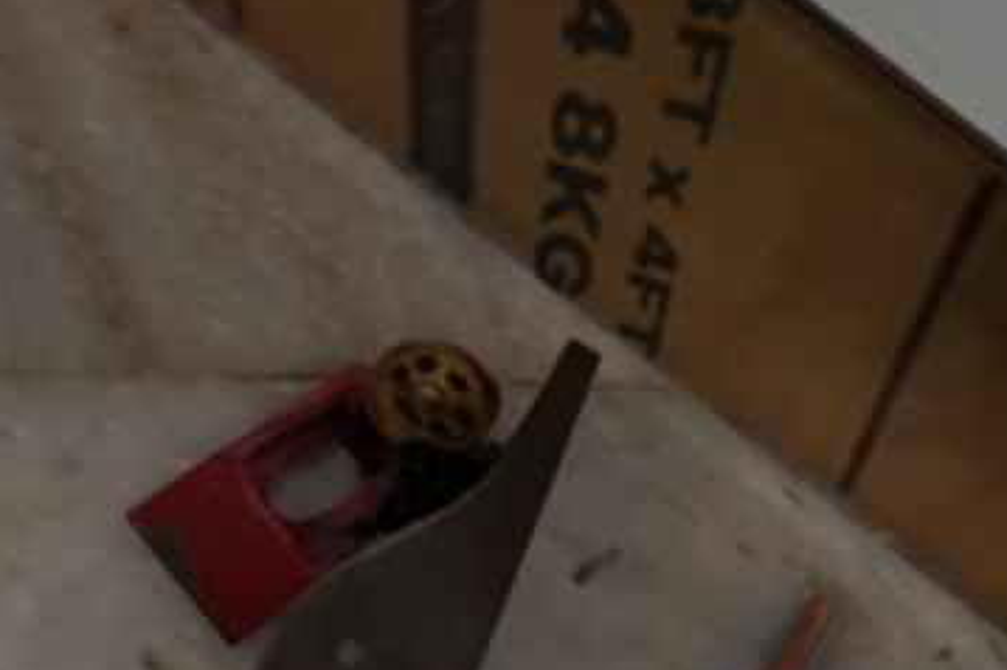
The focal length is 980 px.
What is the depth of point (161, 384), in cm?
23.2
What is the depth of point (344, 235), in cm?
27.9
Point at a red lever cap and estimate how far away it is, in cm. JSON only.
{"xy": [237, 584], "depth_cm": 20.8}
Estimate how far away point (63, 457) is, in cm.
21.3
